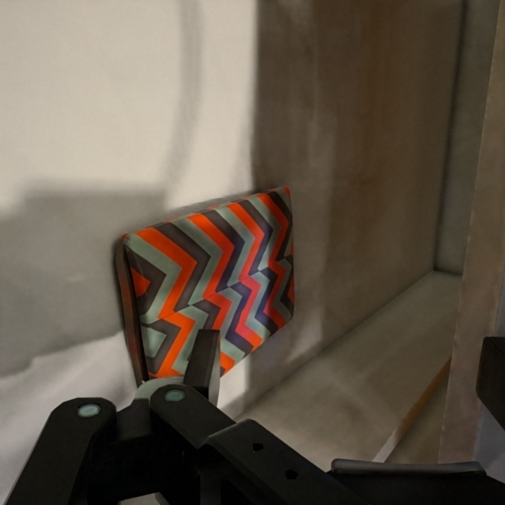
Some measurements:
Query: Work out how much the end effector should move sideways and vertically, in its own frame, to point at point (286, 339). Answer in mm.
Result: left by 13, then down by 47
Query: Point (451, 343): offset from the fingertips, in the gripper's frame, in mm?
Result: right by 108, then down by 76, then forward by 159
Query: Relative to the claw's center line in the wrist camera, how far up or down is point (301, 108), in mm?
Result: up by 83
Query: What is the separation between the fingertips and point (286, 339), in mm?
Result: 115
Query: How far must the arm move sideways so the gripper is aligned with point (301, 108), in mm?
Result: left by 7
